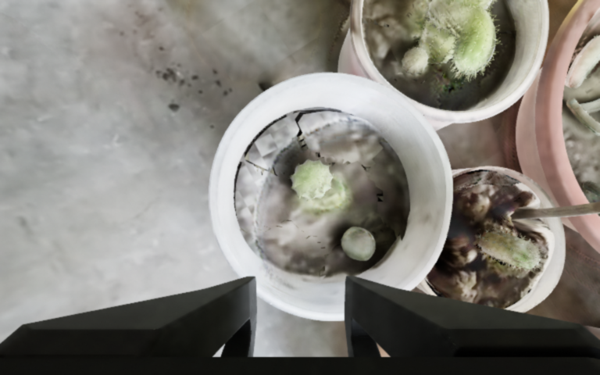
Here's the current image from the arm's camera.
1. Where along the depth axis is the small pot @ (502, 240), counting from the camera? No need to be exact.
About 22 centimetres.
2. What is the Euclidean distance between the small pebble @ (361, 248) and the spot at pixel (405, 47)? No need to be exact.
About 11 centimetres.
3. Check if the white pot @ (385, 112) is closer to camera than the spot at pixel (259, 104). True or false?
False.
4. Quick sanity check: the small pebble @ (361, 248) more than 37 centimetres out from the camera? True or false?
False.
